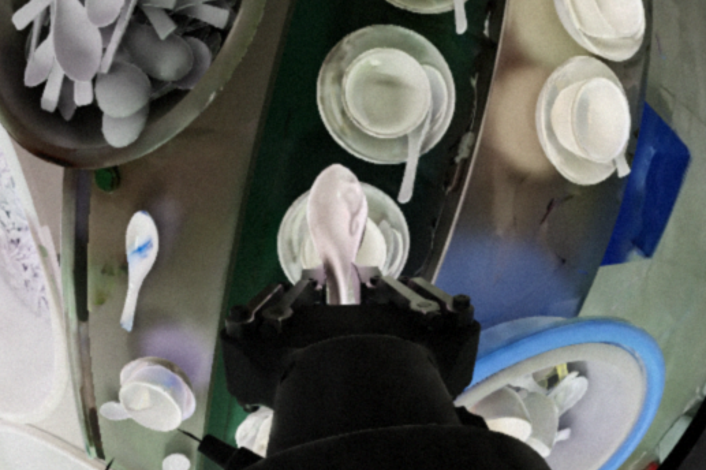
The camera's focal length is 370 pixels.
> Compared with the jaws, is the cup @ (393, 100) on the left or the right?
right
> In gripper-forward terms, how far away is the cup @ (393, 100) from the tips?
0.099 m
